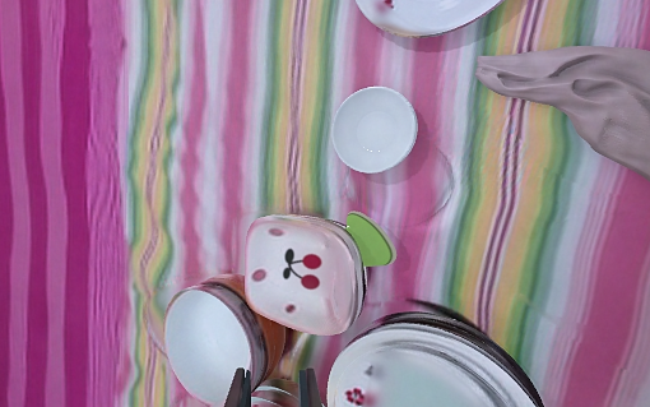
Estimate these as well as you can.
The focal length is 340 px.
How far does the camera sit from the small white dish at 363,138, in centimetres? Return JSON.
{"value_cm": 33.9}
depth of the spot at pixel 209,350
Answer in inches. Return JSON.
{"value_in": 16.1}
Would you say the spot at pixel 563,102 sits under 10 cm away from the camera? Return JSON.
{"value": false}
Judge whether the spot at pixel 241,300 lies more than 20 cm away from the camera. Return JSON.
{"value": true}
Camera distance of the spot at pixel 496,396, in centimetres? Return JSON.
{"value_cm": 26.5}
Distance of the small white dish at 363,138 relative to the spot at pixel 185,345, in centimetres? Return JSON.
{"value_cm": 32.1}
